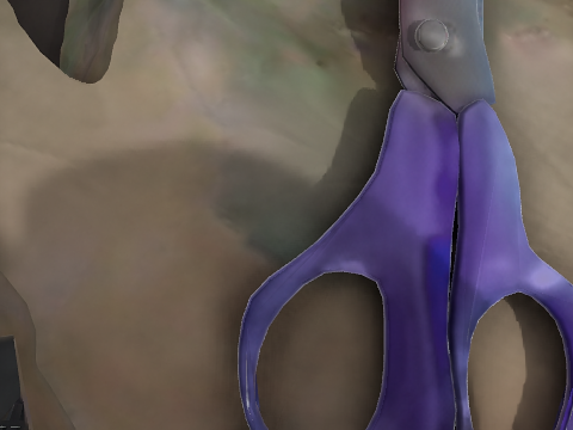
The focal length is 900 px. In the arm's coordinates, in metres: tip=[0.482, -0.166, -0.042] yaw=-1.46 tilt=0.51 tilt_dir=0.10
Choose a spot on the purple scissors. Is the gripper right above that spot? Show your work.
Purple scissors: pixel (433, 65)
Spot straight below the gripper: (404, 334)
Offset right in the picture ≈ 0.004 m
Offset up in the picture ≈ 0.040 m
Picture right, in the arm's axes = (cos(yaw), sin(yaw)) = (cos(-1.46), sin(-1.46)) = (0.111, -0.994)
Picture up, in the arm's axes = (-sin(yaw), cos(yaw)) = (0.994, 0.111)
Move = offset right × picture right + offset up × picture up = 0.004 × (0.111, -0.994) + 0.040 × (0.994, 0.111) = (0.040, 0.000) m
Target = tip + move = (0.482, -0.166) + (0.040, 0.000) = (0.522, -0.166) m
Length of the move = √(0.040² + 0.000²) = 0.040 m
Lined up (within 0.02 m)? 0.040 ≥ 0.02, so no
